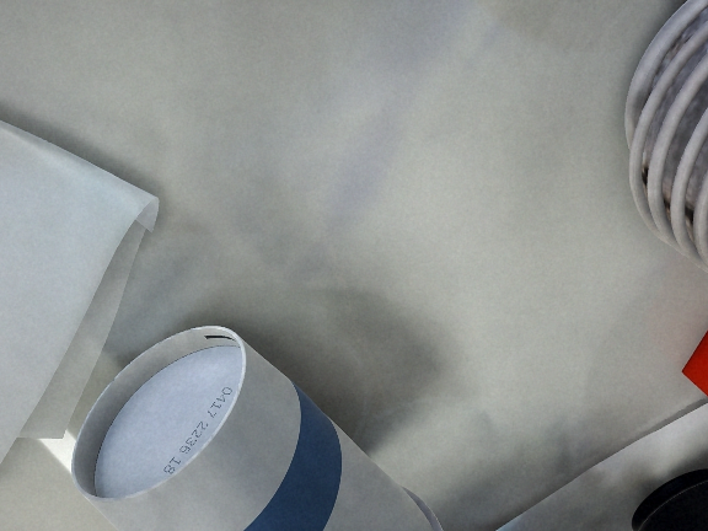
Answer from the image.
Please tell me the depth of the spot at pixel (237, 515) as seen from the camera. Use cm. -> Roughly 15.9 centimetres.
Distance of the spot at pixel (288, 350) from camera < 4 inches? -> No
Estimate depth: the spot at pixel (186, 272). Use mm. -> The depth is 189 millimetres.
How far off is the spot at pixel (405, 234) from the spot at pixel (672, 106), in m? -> The distance is about 0.083 metres.
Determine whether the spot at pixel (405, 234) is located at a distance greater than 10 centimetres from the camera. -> Yes
